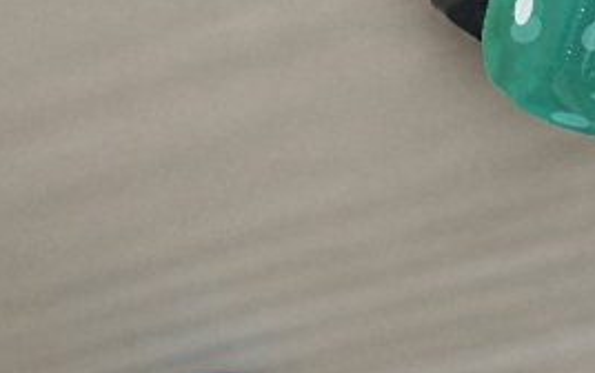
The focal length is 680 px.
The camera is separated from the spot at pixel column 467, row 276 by 87 mm.
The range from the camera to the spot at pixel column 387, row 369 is 93 mm.
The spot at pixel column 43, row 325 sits 84 mm from the camera.
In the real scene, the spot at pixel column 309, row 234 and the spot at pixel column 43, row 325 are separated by 35 mm, point to point.
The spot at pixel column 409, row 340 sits 91 mm from the camera.
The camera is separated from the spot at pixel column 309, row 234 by 82 mm.
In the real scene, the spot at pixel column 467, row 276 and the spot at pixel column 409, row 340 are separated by 11 mm, point to point.
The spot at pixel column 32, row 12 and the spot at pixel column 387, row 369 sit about 62 mm from each other.
